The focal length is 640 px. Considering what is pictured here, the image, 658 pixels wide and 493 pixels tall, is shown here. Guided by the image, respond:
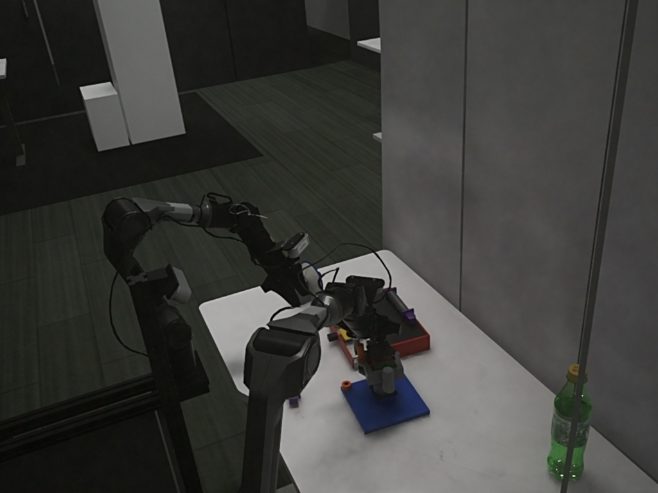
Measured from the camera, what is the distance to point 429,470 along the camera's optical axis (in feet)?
3.944

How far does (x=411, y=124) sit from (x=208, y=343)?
5.366ft

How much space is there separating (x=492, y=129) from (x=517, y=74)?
145 mm

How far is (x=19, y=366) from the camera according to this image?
2828 millimetres

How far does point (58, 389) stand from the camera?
8.737 feet

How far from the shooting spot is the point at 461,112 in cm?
139.0

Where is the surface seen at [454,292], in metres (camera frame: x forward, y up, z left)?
(1.640, -0.118, -0.323)

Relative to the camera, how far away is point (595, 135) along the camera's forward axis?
104.1 cm

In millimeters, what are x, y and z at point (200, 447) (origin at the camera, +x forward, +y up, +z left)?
(2315, -730, 468)

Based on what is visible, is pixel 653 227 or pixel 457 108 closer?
pixel 653 227

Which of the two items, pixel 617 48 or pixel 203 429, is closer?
pixel 617 48

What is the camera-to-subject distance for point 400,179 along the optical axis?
5.766 ft

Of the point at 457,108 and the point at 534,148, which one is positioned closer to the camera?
the point at 534,148

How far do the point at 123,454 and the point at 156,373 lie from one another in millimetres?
366

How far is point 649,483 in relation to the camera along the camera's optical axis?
3.729 feet

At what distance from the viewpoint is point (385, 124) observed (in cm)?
174.9

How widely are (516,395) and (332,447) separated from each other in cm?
41.1

